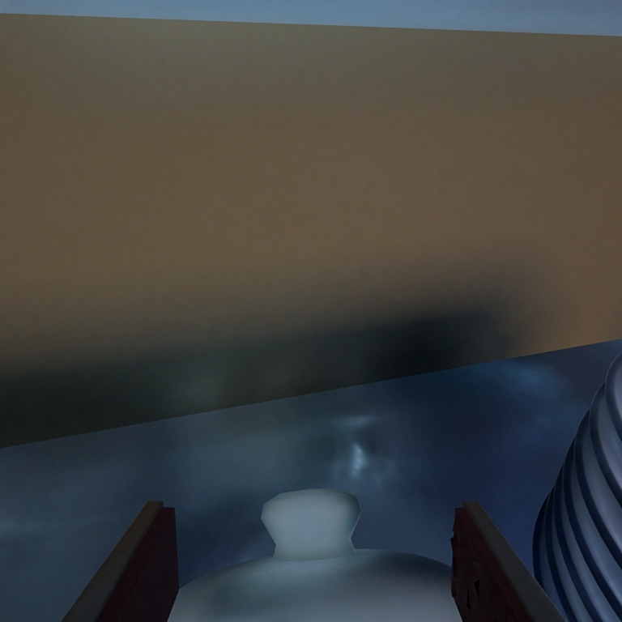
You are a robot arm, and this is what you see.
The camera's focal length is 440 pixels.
Relative to the camera, the spot at x=487, y=598 sits at a depth of 80 mm.
The Euclidean distance from the spot at x=487, y=598 to the spot at x=542, y=610 measures 12 mm.
The distance between the lens and the spot at x=151, y=533 is 89 mm.
A straight line from the spot at x=355, y=571 to the spot at x=607, y=521 would be 86 mm long.
The estimated depth of the spot at x=355, y=571 from the camera is 129 mm.
The depth gap between the spot at x=488, y=596 and the farther spot at x=568, y=569 is 78 mm.
